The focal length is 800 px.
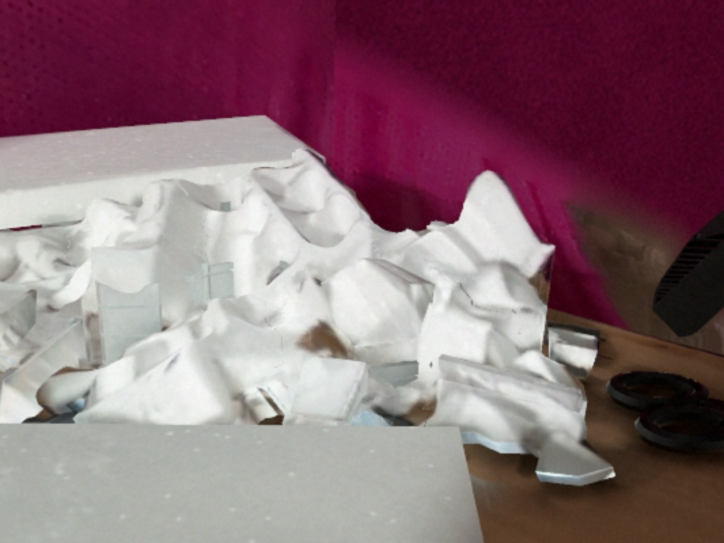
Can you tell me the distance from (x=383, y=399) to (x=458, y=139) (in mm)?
747

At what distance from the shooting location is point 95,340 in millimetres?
376

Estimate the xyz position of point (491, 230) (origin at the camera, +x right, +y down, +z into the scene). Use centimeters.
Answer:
(6.3, -2.0, 38.9)

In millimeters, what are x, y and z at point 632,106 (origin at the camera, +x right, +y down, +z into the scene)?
(380, -232, 1113)

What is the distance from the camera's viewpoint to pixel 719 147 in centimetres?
118.2

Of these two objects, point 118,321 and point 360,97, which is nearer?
point 118,321

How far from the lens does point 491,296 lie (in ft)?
1.24

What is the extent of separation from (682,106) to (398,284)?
96.0 centimetres

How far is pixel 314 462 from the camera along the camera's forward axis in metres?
0.28

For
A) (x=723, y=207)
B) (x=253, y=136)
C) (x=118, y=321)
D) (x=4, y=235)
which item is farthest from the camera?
(x=723, y=207)

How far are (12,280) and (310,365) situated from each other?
0.655ft

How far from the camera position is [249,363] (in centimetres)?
32.1

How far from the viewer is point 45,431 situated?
0.945ft

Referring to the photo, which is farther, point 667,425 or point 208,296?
point 208,296

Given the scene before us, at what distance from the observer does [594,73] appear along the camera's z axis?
42.43 inches

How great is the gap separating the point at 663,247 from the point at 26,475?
1121mm

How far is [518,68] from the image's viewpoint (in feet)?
3.42

